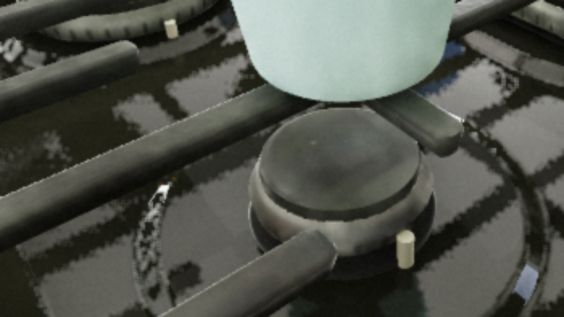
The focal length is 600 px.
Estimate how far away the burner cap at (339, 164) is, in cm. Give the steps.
Physical size: about 5.1 cm
Edges: (258, 164), (420, 164)
Size in pixels = 420 - 258 = 162 px
Distance from the camera = focal length * physical size / size in pixels = 600 * 5.1 / 162 = 18.9 cm
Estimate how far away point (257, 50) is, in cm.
15.3
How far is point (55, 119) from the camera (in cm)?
25.2
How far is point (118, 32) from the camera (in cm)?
28.9
